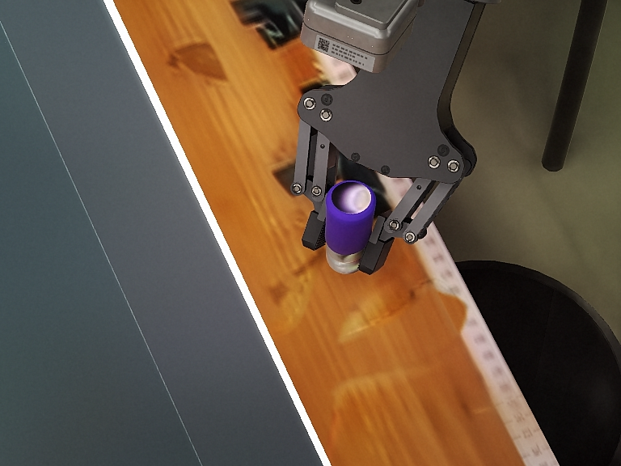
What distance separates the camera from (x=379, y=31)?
1.090m

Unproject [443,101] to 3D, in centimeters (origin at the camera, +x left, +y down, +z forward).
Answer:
(-6.5, -6.5, 122.4)

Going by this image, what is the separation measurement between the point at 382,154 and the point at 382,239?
0.044 metres

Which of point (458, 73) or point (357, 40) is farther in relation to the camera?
point (458, 73)

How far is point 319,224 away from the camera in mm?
1248

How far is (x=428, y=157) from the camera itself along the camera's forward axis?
4.005ft

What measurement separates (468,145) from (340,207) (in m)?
0.074

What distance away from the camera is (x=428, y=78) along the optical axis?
3.984ft

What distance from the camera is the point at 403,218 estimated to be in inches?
48.59

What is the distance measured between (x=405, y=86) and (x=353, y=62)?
119 mm

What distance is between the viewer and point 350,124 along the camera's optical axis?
1231 mm

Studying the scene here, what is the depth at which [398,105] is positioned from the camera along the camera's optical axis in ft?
4.007

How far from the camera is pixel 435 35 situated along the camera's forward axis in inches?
47.63

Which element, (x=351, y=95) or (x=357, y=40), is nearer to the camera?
(x=357, y=40)

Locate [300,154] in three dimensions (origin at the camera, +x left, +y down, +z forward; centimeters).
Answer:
(0.5, -3.9, 124.5)

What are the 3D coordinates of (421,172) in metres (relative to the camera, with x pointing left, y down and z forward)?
(-0.055, -0.030, 1.223)

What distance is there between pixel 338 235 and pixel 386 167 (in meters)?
0.041

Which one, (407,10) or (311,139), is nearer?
(407,10)

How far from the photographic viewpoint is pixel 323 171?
4.075 feet

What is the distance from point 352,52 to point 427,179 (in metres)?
0.143
